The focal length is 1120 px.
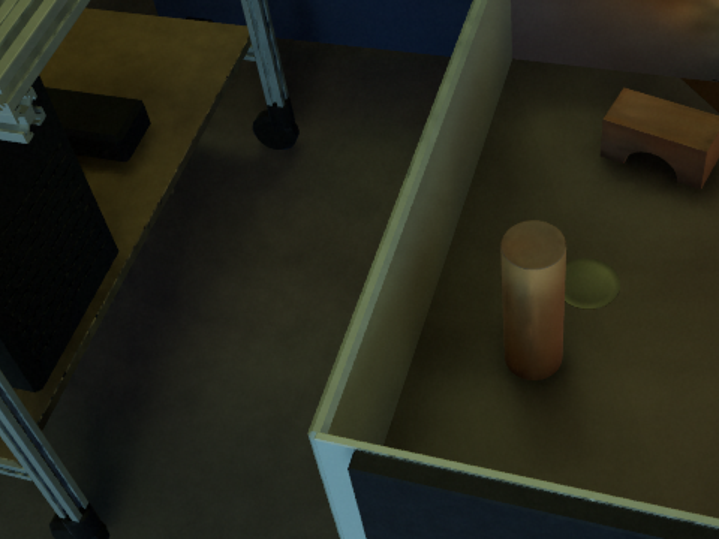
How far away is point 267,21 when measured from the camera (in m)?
1.182

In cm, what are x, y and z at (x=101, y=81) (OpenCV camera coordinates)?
(-27.1, -19.7, 117.3)

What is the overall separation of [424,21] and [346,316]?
412 millimetres

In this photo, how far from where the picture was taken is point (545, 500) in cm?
41.9

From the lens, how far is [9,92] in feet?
1.743

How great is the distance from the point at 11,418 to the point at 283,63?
712 mm

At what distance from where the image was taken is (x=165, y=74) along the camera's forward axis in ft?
3.832

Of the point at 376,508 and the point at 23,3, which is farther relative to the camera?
the point at 23,3

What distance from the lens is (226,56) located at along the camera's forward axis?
1174mm

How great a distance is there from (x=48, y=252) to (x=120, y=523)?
0.944 ft

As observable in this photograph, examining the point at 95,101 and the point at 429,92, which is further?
the point at 429,92

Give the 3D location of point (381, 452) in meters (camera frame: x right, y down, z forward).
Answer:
(0.009, 0.072, 0.441)

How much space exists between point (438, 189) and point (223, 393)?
0.598 m

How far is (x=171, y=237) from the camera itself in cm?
125.7

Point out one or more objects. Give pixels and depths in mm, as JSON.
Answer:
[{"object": "tall wooden cylinder", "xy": [528, 331], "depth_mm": 528}, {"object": "wooden arch block", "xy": [649, 117], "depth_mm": 622}]

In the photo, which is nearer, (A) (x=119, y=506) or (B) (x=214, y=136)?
(A) (x=119, y=506)

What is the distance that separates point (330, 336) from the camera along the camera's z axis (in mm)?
1145

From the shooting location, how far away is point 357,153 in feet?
4.278
